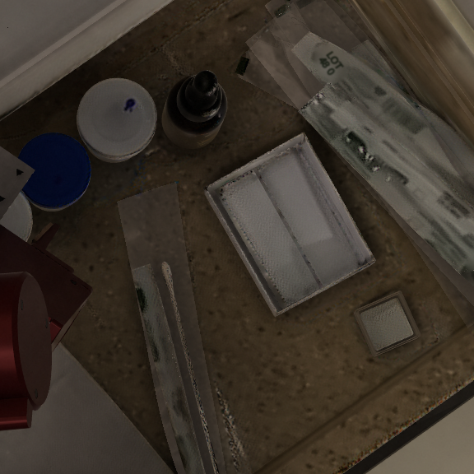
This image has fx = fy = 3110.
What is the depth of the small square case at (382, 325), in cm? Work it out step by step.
Physical size ≈ 2.9 cm
Endpoints: (363, 334), (411, 312)
Size in pixels = sqrt((411 - 363)^2 + (334 - 312)^2) = 53 px
Distance = focal length * physical size / size in pixels = 3110 * 2.9 / 53 = 170.2 cm
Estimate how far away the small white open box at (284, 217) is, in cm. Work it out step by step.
Physical size ≈ 8.1 cm
Endpoints: (252, 159), (325, 289)
Size in pixels = sqrt((325 - 252)^2 + (289 - 159)^2) = 149 px
Distance = focal length * physical size / size in pixels = 3110 * 8.1 / 149 = 169.1 cm
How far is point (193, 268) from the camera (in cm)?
169.7
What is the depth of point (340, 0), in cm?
171.8
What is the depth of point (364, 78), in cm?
169.9
